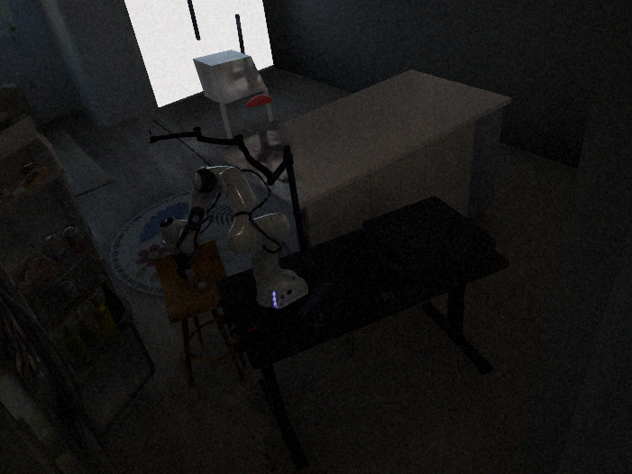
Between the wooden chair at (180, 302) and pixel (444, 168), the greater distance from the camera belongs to pixel (444, 168).
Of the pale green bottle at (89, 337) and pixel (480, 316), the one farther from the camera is pixel (480, 316).
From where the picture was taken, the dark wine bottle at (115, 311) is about 8ft away.
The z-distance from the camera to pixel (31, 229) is 7ft.
